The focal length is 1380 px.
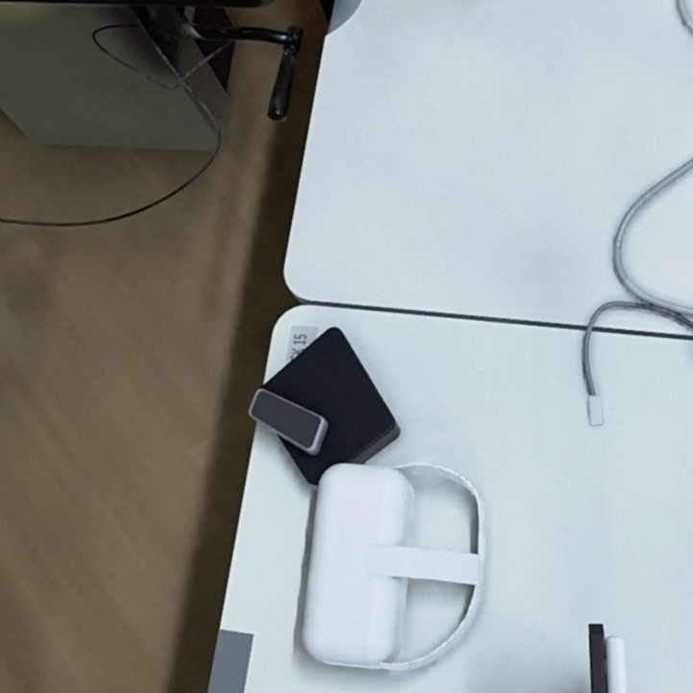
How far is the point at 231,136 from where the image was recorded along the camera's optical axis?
233.7 centimetres

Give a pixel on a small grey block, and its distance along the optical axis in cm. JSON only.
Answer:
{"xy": [270, 405], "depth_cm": 135.5}

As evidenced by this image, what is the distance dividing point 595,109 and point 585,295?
0.677ft

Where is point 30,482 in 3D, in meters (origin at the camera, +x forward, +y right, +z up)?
(2.222, -0.509, -0.219)

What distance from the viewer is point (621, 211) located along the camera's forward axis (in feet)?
4.623

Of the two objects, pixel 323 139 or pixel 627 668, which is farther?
pixel 323 139

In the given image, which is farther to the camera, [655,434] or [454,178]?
[454,178]

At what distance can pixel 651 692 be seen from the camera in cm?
127.1

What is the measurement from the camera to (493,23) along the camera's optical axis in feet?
4.917

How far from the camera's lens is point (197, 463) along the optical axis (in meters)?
2.179

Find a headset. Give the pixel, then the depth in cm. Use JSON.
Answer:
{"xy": [371, 608], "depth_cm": 126.0}

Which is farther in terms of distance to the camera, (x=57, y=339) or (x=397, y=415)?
(x=57, y=339)

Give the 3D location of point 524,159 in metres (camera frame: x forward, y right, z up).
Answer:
(1.445, 0.187, 0.196)

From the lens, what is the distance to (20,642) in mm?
2148

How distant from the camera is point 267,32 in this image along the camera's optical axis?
154.8cm

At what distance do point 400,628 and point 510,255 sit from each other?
1.295 feet

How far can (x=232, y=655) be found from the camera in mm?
1352

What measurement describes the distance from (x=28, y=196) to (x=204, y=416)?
0.526m

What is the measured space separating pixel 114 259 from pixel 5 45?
1.382 feet
